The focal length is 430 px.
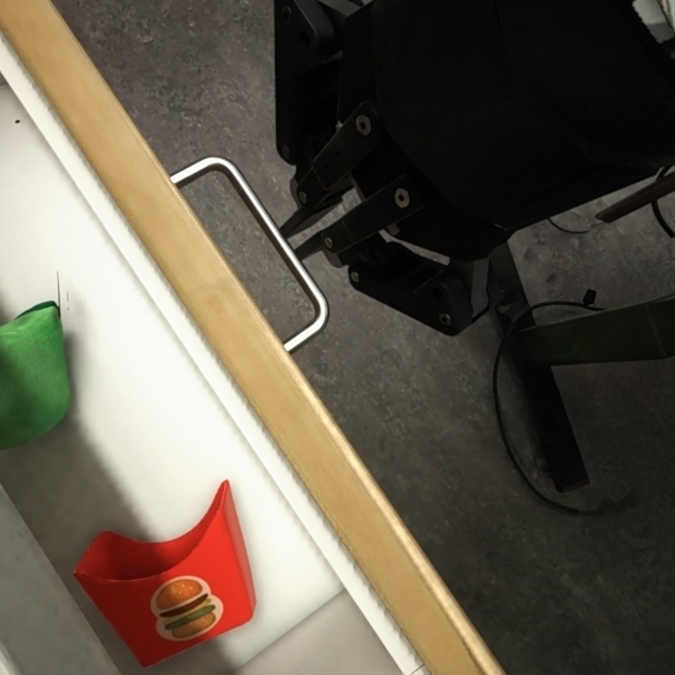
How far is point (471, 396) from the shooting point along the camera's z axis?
0.992 m

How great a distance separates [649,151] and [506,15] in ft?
0.122

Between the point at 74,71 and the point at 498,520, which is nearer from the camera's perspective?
the point at 74,71

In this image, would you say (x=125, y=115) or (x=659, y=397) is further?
(x=659, y=397)

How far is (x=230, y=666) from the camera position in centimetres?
24.4

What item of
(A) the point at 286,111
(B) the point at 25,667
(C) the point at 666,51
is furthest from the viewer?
(A) the point at 286,111

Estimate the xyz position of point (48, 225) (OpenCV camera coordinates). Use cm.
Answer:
(-17.2, -6.7, 25.9)

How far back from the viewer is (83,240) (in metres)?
0.260

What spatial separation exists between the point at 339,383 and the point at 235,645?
73.2cm

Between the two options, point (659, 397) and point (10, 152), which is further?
point (659, 397)

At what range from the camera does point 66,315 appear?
0.837ft

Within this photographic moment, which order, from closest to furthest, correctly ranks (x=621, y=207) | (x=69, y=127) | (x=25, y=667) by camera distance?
(x=25, y=667)
(x=69, y=127)
(x=621, y=207)

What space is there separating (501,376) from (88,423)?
916mm

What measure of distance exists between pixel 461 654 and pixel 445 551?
3.007 ft

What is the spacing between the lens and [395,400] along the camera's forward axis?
977 millimetres

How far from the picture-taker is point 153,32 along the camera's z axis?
1.016 metres

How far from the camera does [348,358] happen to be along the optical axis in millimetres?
978

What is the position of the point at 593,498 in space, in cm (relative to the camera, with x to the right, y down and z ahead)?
(58.6, 36.8, 99.2)

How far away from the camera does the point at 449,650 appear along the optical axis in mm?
138

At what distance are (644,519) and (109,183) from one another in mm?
1249

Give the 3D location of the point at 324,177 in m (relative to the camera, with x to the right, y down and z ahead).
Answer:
(-0.005, -0.060, 0.163)

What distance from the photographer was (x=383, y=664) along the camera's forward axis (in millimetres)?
176

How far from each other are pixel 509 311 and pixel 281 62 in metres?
0.869
